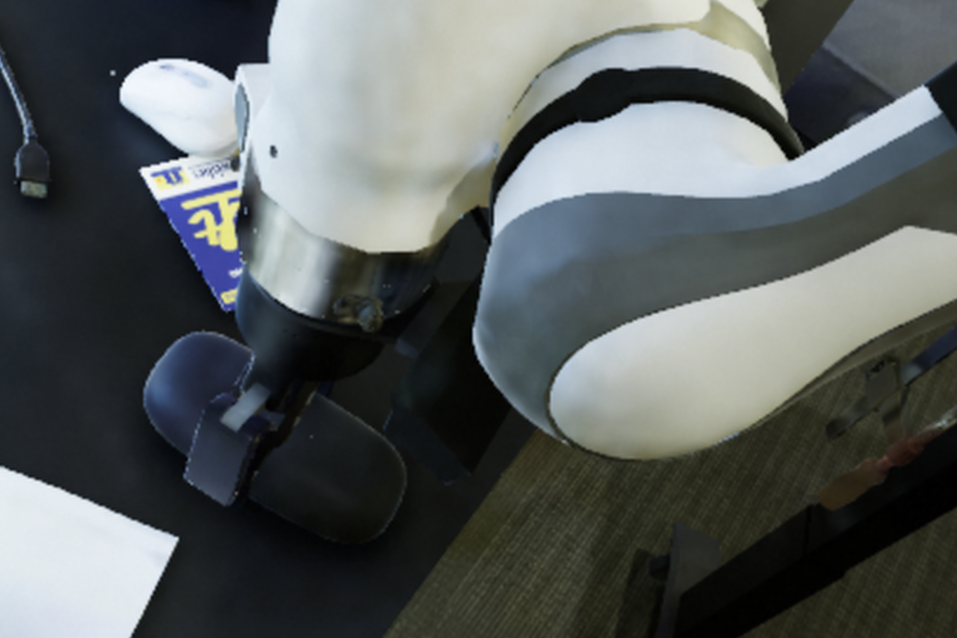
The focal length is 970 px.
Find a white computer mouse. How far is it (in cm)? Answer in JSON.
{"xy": [186, 109], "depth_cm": 65.4}
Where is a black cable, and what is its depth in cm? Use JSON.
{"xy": [34, 161], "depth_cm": 62.9}
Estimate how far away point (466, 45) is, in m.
0.282
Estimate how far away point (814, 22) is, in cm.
95.8
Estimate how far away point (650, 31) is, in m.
0.298
